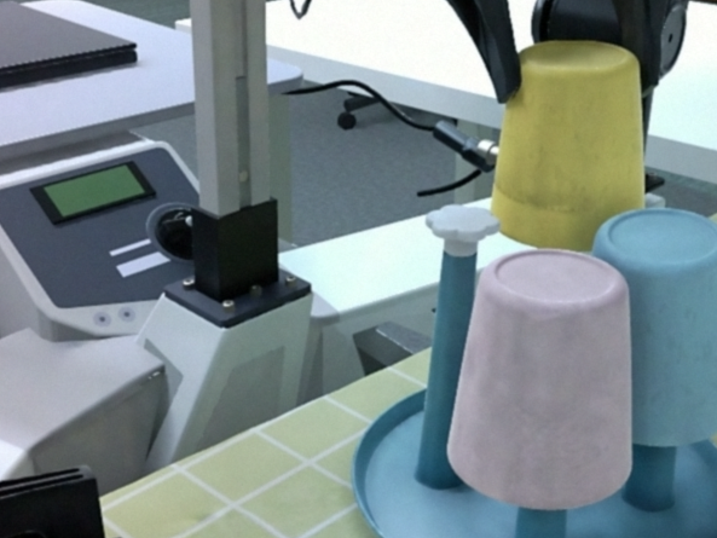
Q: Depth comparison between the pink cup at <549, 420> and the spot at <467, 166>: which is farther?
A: The spot at <467, 166>.
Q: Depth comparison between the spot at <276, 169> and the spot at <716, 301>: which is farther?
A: The spot at <276, 169>.
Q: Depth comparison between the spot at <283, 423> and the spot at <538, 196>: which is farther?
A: The spot at <283, 423>.
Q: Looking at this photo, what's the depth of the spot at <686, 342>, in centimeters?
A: 44.7 cm.
